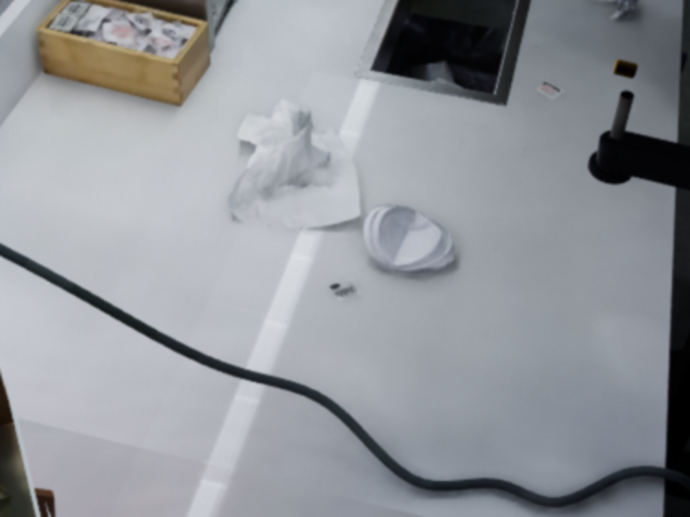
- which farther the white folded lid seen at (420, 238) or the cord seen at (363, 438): The white folded lid.
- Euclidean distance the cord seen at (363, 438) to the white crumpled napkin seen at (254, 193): 13 inches.
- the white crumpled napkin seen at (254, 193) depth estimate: 44 inches.
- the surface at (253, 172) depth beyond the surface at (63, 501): 10 inches.
